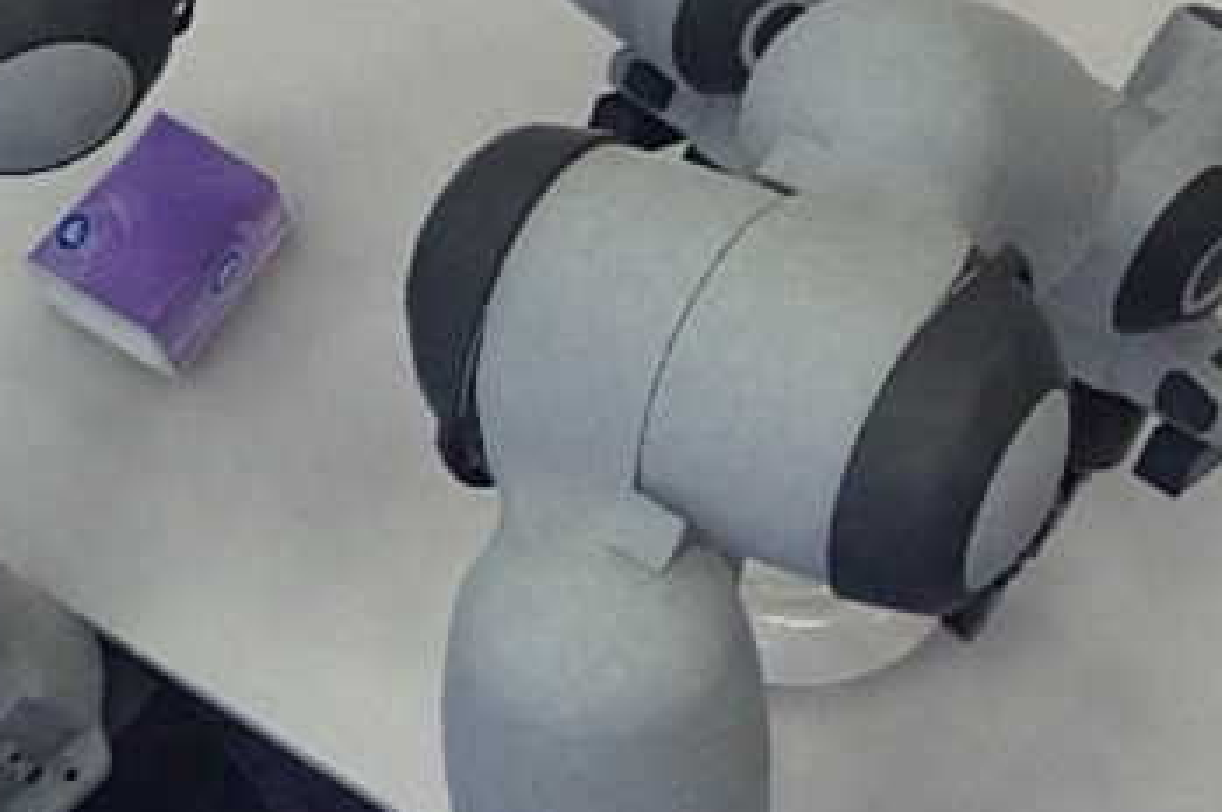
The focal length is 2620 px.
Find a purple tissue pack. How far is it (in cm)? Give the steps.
Location: (162, 232)
Edges: (91, 330), (229, 147)
Size in the image = √((229 − 91)² + (330 − 147)²) = 229 px
True size ≈ 13.3 cm
Distance = focal length × true size / size in the image = 2620 × 13.3 / 229 = 152.2 cm
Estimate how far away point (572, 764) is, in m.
0.798
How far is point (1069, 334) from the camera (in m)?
1.244
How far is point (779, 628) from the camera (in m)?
1.362
